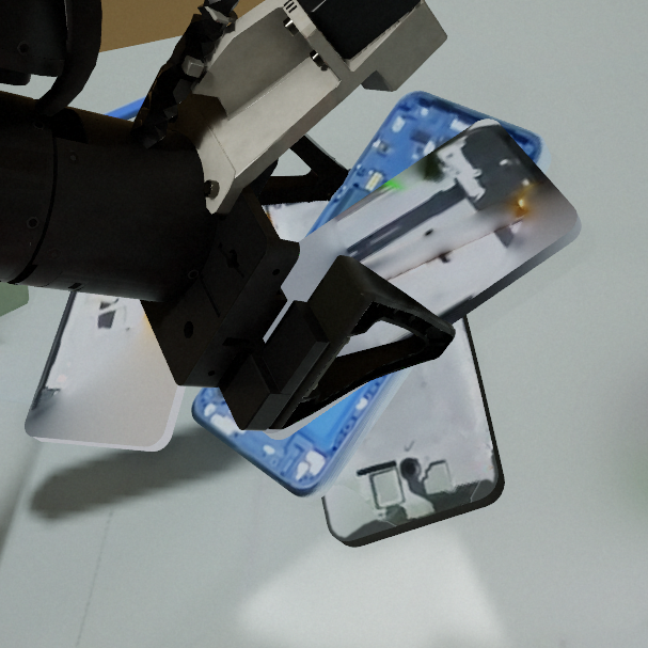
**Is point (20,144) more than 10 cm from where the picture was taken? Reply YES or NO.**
YES

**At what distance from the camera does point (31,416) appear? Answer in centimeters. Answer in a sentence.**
It's roughly 50 cm from the lens.

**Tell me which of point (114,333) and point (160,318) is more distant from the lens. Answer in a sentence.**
Point (114,333) is further away.

